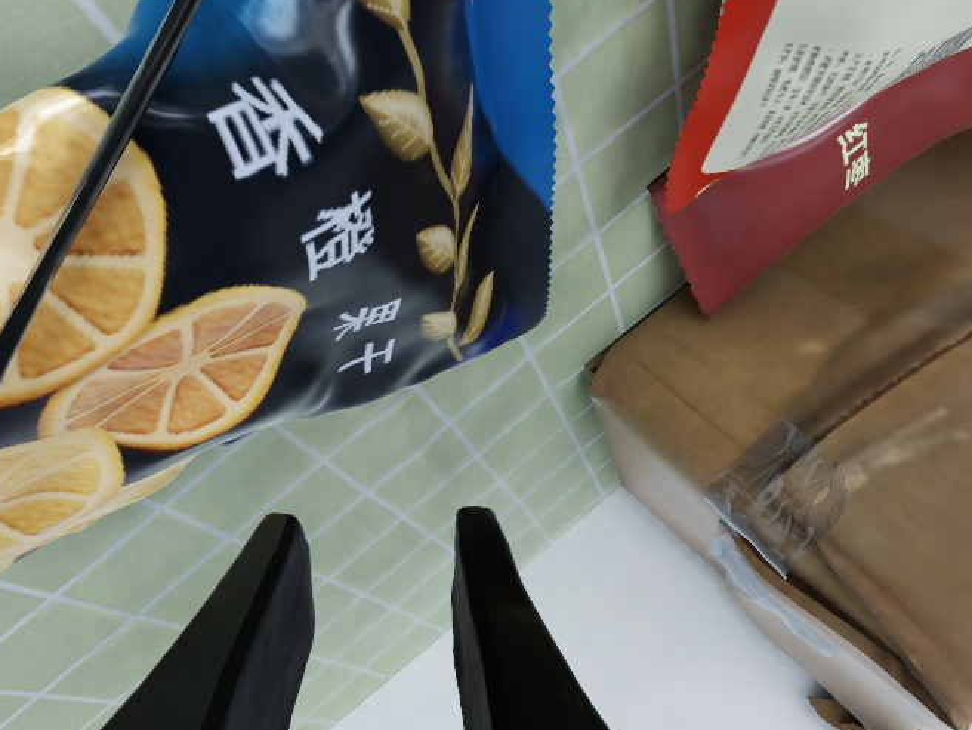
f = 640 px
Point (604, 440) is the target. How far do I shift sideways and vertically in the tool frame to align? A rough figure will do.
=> right by 12 cm; down by 16 cm
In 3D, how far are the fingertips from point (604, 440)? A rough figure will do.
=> 30 cm
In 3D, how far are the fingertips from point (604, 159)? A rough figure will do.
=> 18 cm
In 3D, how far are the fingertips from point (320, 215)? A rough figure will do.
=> 6 cm
